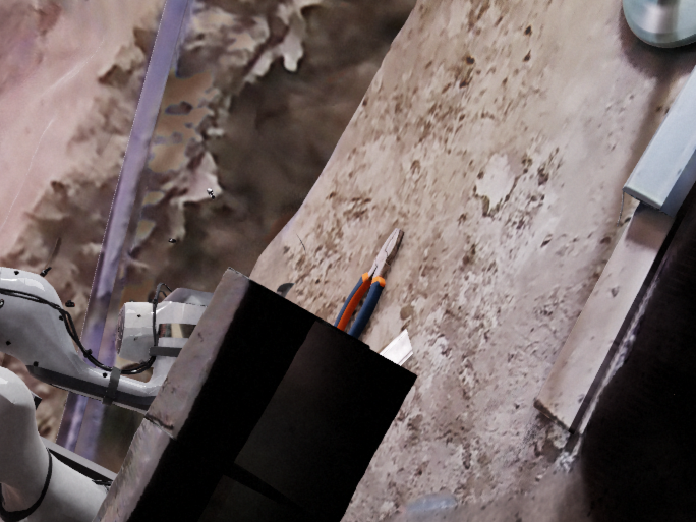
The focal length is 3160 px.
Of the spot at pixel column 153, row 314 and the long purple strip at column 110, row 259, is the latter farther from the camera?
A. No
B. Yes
B.

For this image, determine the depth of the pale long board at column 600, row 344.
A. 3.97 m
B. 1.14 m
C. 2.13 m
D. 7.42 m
A.

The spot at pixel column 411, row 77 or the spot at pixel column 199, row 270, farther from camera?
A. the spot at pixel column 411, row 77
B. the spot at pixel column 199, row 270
B.

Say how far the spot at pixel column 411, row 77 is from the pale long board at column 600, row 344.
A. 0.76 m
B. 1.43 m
A.

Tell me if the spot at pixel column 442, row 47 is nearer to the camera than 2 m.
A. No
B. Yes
A.

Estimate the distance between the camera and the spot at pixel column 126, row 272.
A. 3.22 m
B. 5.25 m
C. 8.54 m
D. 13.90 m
B.

